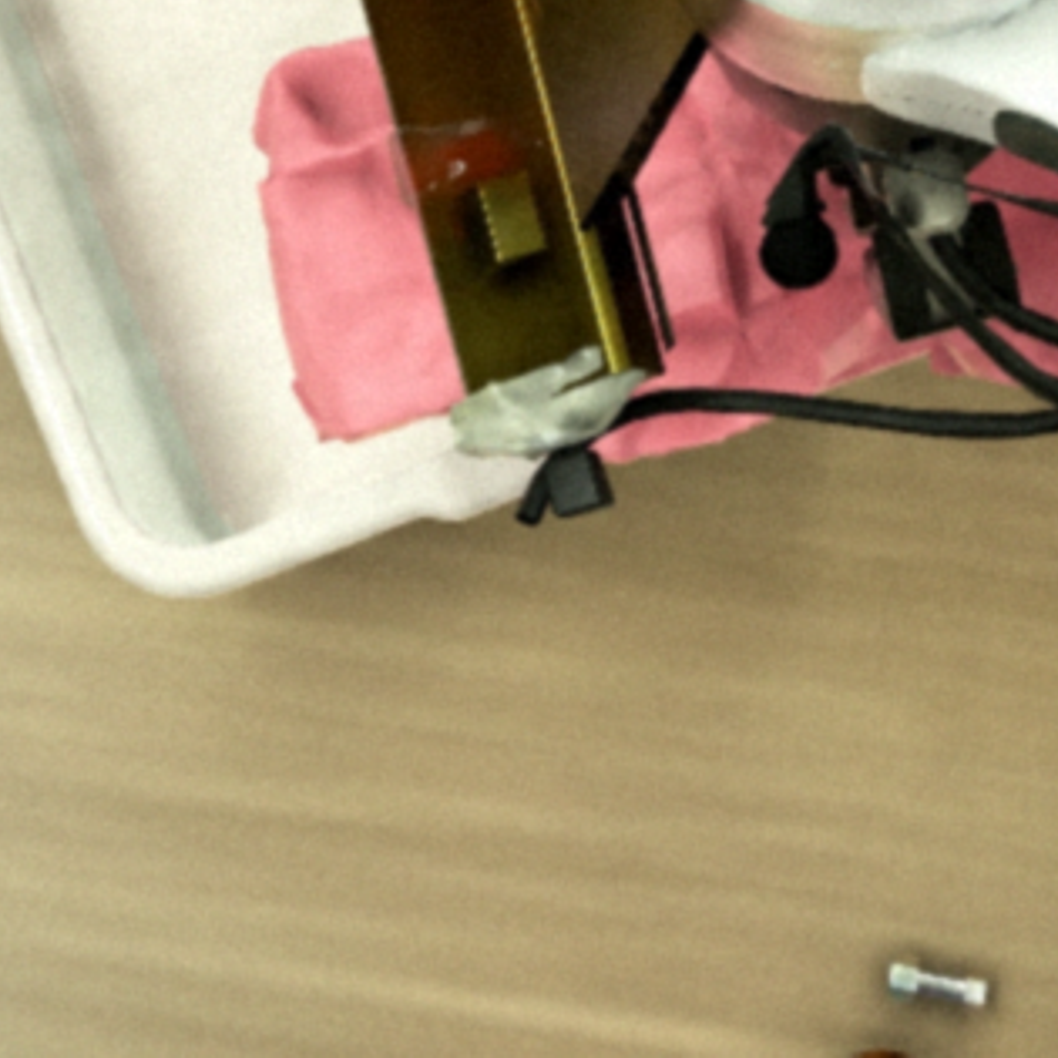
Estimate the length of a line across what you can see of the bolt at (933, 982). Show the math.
Real size ≈ 2.8 cm
Edge pixels: (890, 975), (983, 992)
Apparent size = √((983 - 890)² + (992 - 975)²) = 95 px
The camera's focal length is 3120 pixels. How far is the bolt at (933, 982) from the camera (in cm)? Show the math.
Distance = focal length × real size / apparent size = 3120 × 2.8 / 95 = 92.0 cm
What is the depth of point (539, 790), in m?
0.956
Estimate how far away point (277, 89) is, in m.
0.790
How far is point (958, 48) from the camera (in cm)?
53.0
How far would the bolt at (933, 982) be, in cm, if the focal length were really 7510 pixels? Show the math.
Distance = focal length × real size / apparent size = 7510 × 2.8 / 95 = 221.3 cm
